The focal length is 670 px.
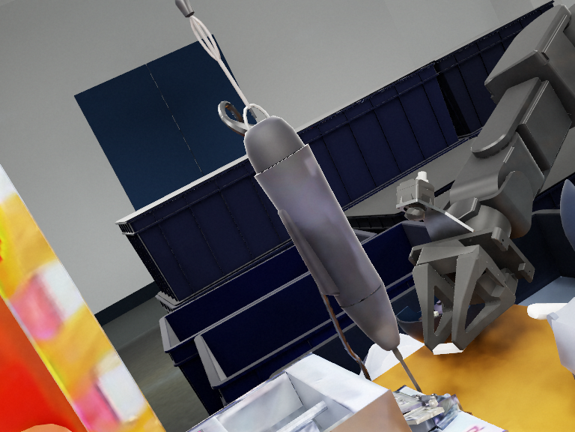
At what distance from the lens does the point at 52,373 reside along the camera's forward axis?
0.56 m

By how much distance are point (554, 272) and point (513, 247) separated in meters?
0.84

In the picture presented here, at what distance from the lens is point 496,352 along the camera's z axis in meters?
0.67

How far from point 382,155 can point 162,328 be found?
3.495ft

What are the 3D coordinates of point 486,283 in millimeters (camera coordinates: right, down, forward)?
(178, 61, 596)

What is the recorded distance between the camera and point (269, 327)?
1748mm

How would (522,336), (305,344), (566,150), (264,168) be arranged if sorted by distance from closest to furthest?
1. (264,168)
2. (522,336)
3. (305,344)
4. (566,150)

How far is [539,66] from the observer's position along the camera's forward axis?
2.530ft

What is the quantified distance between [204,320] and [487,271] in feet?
5.49

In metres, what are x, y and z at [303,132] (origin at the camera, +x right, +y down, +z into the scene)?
(0.058, -0.301, 2.396)

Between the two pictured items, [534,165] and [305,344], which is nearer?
[534,165]

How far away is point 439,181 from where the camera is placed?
2.08 m

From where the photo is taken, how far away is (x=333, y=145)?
8.042ft

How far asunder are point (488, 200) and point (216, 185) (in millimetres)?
1693

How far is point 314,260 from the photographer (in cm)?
47.4

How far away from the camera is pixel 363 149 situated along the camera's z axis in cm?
249.5

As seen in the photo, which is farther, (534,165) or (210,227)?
(210,227)
